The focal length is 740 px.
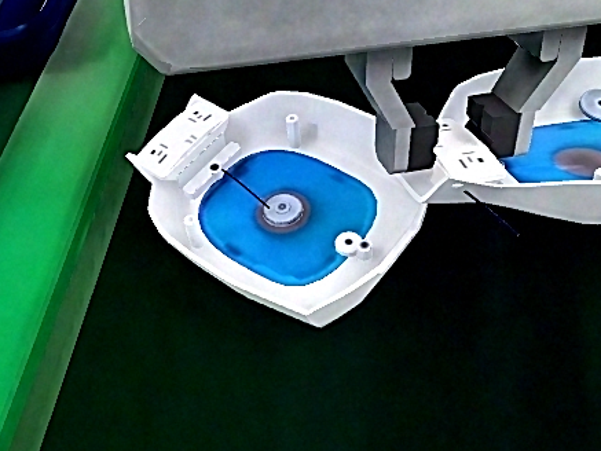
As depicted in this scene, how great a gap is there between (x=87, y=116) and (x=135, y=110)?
2.5 centimetres

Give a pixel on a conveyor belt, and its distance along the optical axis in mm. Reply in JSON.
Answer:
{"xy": [51, 384], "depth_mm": 257}

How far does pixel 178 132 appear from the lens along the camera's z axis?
0.302 metres

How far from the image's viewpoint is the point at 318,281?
0.271m

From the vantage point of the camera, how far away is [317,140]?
1.022 feet

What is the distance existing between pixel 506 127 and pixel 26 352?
0.178m

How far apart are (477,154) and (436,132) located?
0.016m

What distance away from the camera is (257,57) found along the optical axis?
0.200 metres

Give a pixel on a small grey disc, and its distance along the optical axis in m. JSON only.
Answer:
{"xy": [592, 107], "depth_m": 0.296}

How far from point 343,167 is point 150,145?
3.10 inches

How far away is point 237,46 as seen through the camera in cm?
19.6

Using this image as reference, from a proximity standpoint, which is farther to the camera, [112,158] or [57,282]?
[112,158]

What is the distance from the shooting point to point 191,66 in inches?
7.74

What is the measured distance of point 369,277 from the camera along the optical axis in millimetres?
252

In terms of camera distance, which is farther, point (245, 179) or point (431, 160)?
point (245, 179)

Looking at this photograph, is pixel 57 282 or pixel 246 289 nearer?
pixel 246 289

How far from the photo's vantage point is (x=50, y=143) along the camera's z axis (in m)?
0.315

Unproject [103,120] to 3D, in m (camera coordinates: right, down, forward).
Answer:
(-0.087, -0.047, 0.322)

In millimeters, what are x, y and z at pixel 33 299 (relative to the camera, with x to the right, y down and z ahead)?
(-98, 27, 266)
